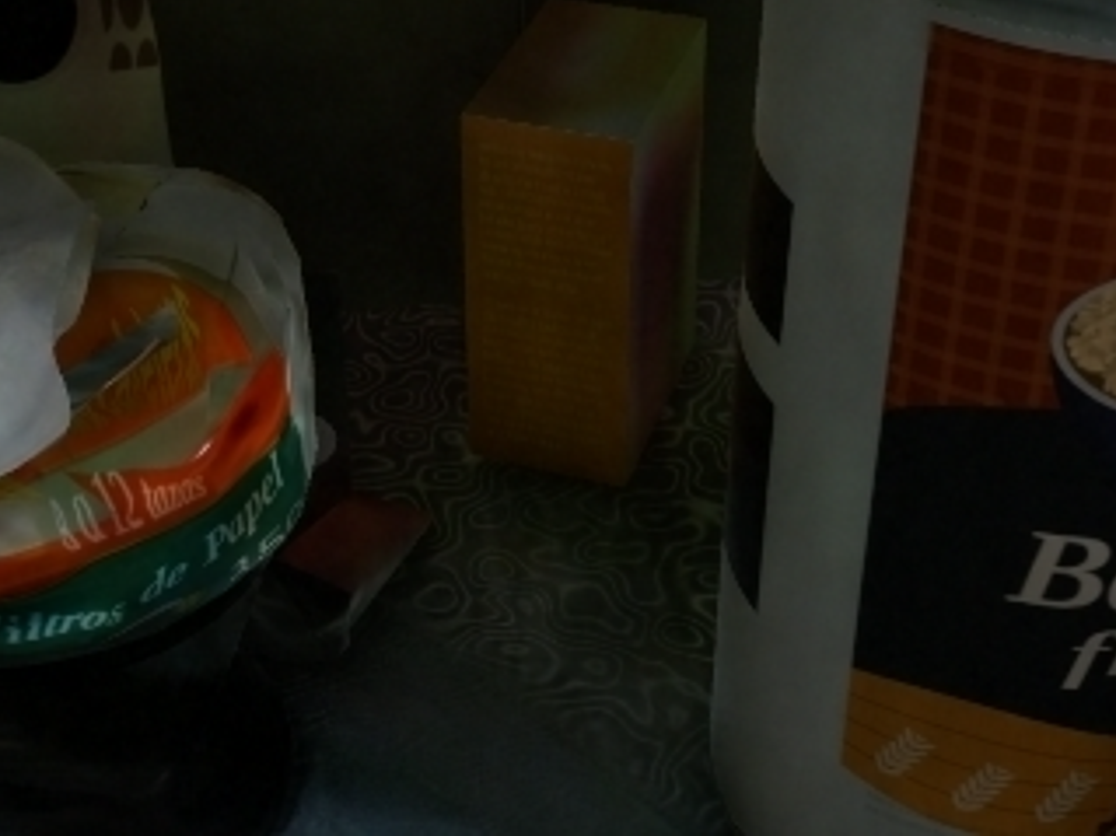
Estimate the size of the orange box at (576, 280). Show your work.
True size ≈ 13.9 cm
Edge pixels: (569, 475), (587, 0)
Size in the image = sqrt((587 - 569)^2 + (475 - 0)^2) = 475 px
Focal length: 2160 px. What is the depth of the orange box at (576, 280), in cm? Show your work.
Distance from the camera = focal length * true size / size in the image = 2160 * 13.9 / 475 = 63.2 cm
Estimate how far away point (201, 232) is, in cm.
46.8
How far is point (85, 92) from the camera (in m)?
0.577
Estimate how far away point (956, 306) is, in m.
0.390
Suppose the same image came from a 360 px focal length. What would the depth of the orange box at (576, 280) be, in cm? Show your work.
Distance from the camera = focal length * true size / size in the image = 360 * 13.9 / 475 = 10.5 cm
